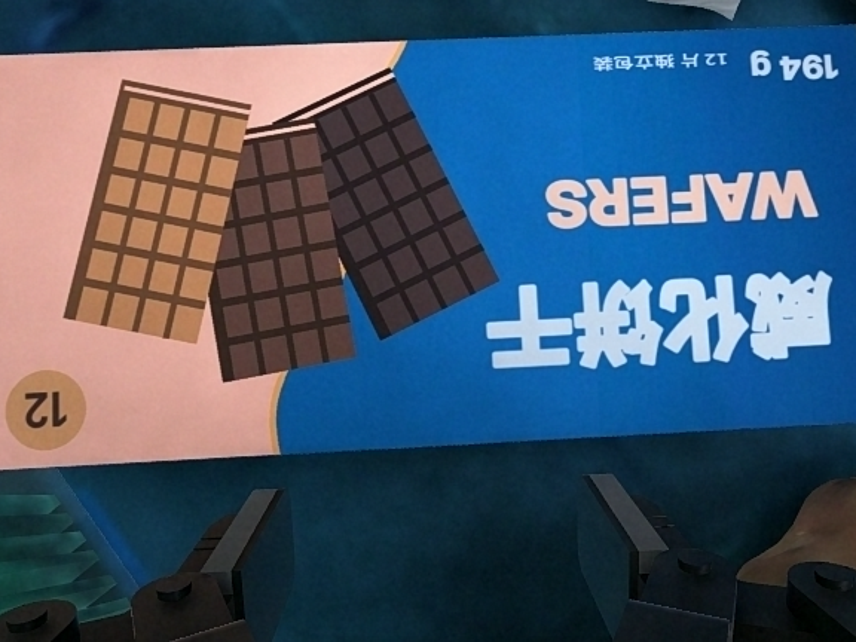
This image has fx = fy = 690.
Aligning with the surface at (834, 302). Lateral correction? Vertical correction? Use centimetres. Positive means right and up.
+9.4, +4.6
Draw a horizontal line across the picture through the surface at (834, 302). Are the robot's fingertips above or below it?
below
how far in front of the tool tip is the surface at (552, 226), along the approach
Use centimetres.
2.3
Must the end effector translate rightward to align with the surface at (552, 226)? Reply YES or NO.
YES
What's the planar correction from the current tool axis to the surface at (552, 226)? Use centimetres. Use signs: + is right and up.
+2.8, +6.4
